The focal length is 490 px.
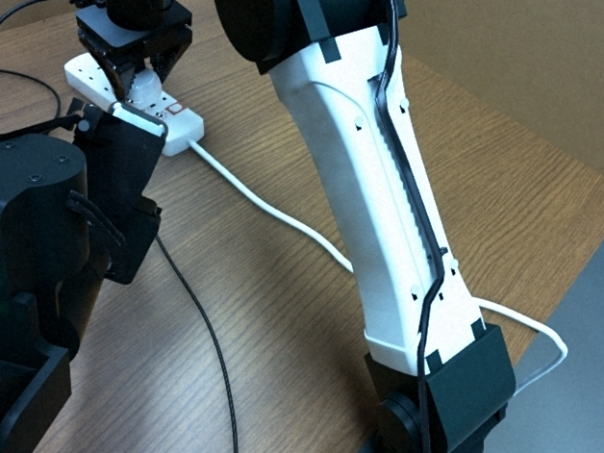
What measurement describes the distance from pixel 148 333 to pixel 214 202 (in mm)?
180

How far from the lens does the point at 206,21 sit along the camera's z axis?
2.729 ft

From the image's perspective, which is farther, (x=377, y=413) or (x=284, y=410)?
(x=284, y=410)

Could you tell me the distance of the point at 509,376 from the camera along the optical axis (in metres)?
0.312

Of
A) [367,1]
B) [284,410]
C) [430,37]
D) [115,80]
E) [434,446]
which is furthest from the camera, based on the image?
[430,37]

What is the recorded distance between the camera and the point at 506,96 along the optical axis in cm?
77.2

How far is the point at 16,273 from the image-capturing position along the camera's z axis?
0.227 m

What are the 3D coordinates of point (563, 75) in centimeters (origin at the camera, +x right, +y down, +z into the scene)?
(37.0, -21.4, 69.7)

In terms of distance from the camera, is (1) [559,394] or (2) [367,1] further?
(1) [559,394]

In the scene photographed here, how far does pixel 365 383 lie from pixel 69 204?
342 millimetres

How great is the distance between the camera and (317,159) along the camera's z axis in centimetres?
29.5

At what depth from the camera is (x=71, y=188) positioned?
9.30 inches

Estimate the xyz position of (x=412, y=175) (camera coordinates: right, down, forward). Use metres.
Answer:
(0.060, -0.028, 0.269)

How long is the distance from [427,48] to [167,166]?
19.09 inches

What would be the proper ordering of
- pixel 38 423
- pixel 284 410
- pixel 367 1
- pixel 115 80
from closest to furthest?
pixel 38 423 → pixel 367 1 → pixel 284 410 → pixel 115 80

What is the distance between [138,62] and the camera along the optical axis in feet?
1.901

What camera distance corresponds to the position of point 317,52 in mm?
250

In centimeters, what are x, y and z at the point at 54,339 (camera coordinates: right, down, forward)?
(-13.4, 6.2, 26.9)

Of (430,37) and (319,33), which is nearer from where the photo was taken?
(319,33)

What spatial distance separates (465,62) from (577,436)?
1.019 meters

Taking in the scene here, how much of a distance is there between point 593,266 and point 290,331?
1.473m

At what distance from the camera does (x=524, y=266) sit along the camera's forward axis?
1.965ft

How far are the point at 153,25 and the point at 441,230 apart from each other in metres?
0.381
